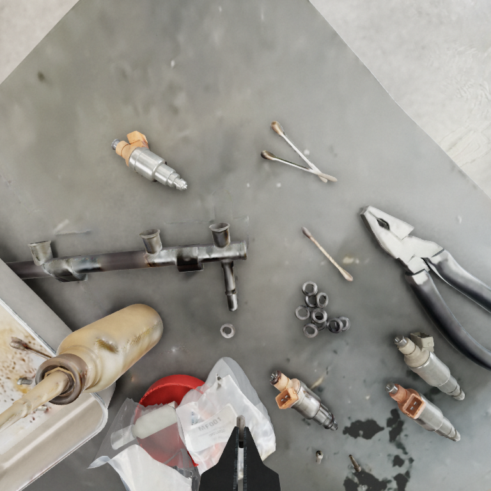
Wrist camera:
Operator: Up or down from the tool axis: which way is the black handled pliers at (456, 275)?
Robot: up
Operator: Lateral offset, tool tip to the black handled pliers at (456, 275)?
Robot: right: 180 millimeters
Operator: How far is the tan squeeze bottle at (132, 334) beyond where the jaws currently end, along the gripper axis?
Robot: approximately 78 millimeters
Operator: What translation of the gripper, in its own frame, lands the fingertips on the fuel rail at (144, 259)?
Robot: left: 90 millimeters, up: 72 millimeters, forward: 114 millimeters
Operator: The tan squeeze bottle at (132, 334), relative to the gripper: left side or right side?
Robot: left
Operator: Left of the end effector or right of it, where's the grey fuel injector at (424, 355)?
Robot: right
